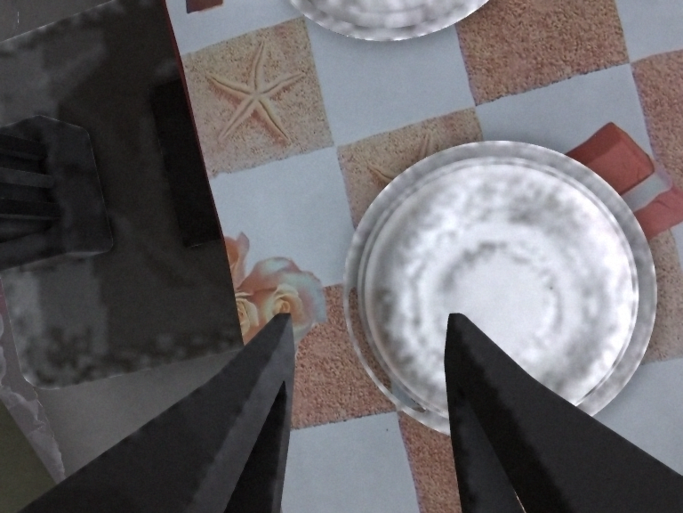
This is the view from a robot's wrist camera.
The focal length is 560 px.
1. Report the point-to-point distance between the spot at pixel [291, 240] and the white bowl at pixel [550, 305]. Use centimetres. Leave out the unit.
12.4
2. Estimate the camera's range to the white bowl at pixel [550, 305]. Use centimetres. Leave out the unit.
20.6
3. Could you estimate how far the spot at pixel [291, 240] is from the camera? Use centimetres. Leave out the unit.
27.2
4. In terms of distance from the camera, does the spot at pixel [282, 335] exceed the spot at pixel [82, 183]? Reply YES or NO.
NO.
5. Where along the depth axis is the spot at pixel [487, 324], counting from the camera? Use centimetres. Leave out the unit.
21.1
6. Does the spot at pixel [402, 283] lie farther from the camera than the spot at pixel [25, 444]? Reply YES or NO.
NO.
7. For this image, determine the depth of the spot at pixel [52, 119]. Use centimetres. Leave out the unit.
63.8
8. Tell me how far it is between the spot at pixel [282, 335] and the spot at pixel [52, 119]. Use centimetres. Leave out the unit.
64.4
